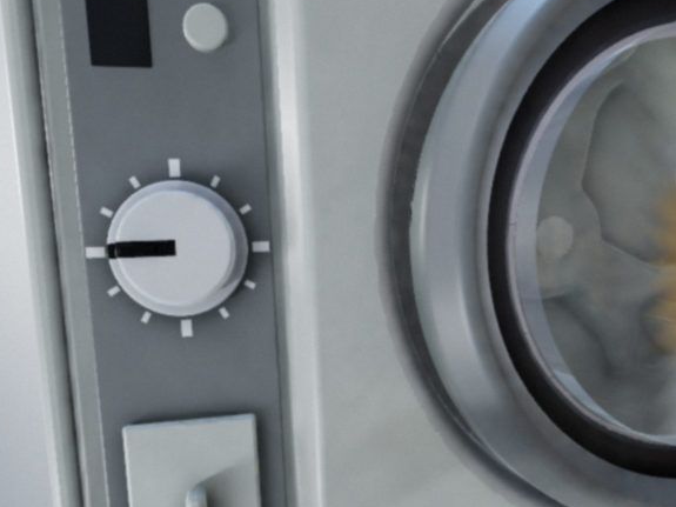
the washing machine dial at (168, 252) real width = 49 mm.
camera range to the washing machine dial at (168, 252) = 184 mm.
